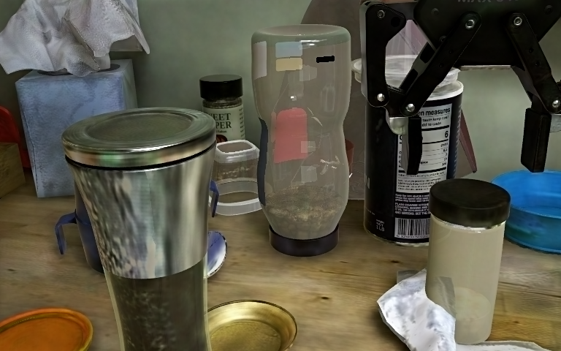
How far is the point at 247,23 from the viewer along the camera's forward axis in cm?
69.3

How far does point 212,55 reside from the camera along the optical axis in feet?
2.352

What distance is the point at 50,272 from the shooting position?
51.5 centimetres

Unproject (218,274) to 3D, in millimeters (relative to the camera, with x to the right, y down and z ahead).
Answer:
(-52, 84, 503)

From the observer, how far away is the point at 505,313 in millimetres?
439

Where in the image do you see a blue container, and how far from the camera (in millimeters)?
(83,230), 496 millimeters

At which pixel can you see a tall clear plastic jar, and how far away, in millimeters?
(289, 184), 492 millimeters

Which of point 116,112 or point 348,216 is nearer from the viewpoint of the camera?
point 116,112

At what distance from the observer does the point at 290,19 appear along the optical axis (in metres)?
0.680

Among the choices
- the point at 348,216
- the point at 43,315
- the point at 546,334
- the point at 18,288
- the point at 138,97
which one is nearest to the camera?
the point at 546,334

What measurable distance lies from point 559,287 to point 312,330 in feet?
0.667

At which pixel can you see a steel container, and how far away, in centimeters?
(152, 151), 22.2 centimeters

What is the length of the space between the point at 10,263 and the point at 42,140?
0.166m

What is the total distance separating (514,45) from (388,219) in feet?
0.762

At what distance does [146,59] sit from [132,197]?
0.542 meters

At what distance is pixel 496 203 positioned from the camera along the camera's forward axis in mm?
368

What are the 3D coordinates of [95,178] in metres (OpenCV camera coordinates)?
(-0.071, 0.001, 0.228)

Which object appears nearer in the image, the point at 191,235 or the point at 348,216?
the point at 191,235

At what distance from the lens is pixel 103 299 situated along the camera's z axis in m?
0.473

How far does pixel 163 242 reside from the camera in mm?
243
